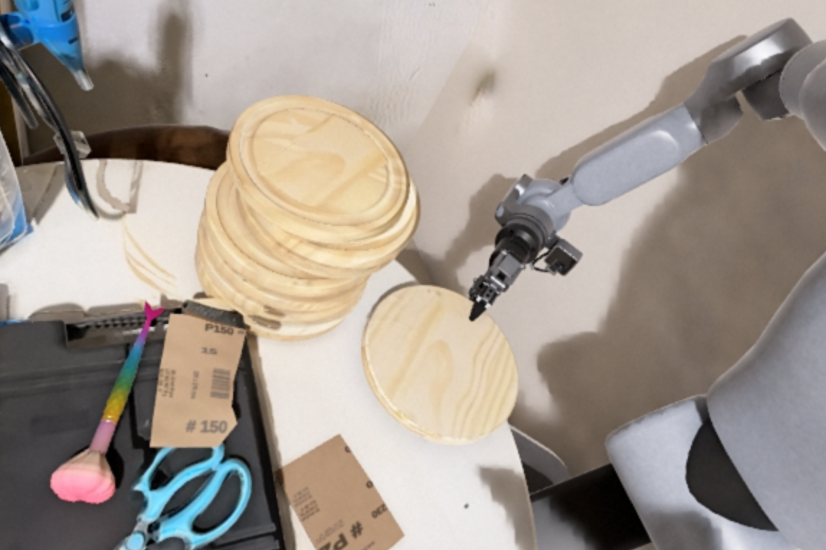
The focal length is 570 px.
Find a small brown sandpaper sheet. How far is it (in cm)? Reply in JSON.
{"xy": [331, 503], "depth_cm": 59.1}
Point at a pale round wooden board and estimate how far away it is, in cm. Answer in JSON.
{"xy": [436, 356], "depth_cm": 68.7}
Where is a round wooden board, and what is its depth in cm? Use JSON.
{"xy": [312, 269], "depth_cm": 59.4}
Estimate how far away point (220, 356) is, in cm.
56.8
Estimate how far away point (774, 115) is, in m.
0.75
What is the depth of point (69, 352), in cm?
52.8
